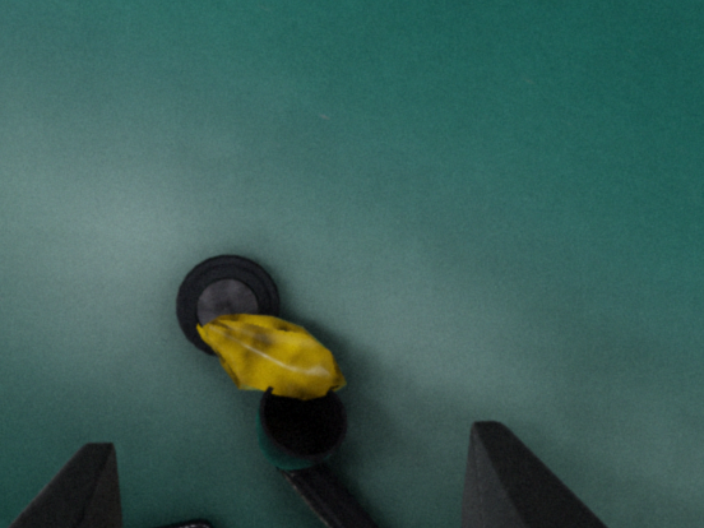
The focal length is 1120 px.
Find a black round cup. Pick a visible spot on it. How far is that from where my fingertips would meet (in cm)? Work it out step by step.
Where the fingertips would meet: pixel (291, 476), depth ≈ 11.5 cm
Black round cup: pixel (240, 309), depth ≈ 16.8 cm
Forward = object depth − fingertip depth = 16.8 − 11.5 = 5.3 cm
Right of the fingertips ≈ -0.8 cm
Down from the fingertips ≈ -1.2 cm
Total distance = √(forward² + right² + down²) = √(5.3² + (-0.8)² + (-1.2)²) = 5.5 cm
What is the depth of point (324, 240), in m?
0.174
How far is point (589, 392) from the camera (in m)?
0.176
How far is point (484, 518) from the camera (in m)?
0.103
